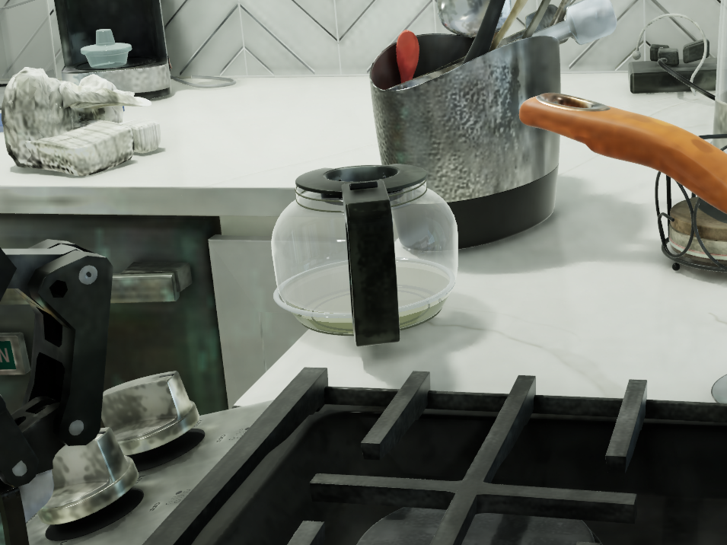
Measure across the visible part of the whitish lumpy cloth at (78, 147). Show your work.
Actual size ≈ 14.4 cm
Edge pixels: (26, 147), (158, 147)
Size in the image = 158 − 26 = 132 px
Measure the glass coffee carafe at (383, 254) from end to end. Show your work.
Actual size ≈ 12.5 cm
Edge pixels: (273, 259), (458, 251)
Size in the image = √((458 − 273)² + (259 − 251)²) = 185 px
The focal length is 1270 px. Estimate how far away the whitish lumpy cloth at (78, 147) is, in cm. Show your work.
Distance = focal length × actual size / size in the image = 1270 × 14.4 / 132 = 138.5 cm
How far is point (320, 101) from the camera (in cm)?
169.6
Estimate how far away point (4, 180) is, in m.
1.350
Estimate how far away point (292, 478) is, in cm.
66.4
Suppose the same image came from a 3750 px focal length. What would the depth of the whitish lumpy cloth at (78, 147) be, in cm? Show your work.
Distance = focal length × actual size / size in the image = 3750 × 14.4 / 132 = 409.1 cm
